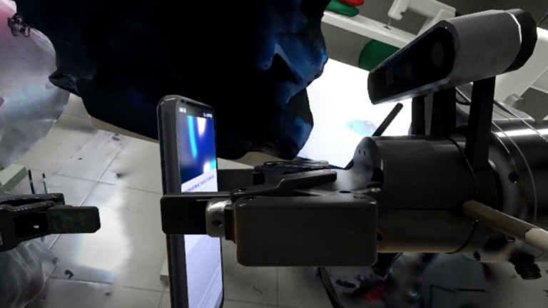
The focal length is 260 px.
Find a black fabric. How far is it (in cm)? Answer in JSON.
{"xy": [107, 110], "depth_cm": 29.5}
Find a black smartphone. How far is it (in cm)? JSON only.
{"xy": [198, 142], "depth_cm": 17.1}
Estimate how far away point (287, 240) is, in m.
0.104
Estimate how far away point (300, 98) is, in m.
0.350
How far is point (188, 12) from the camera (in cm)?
23.5
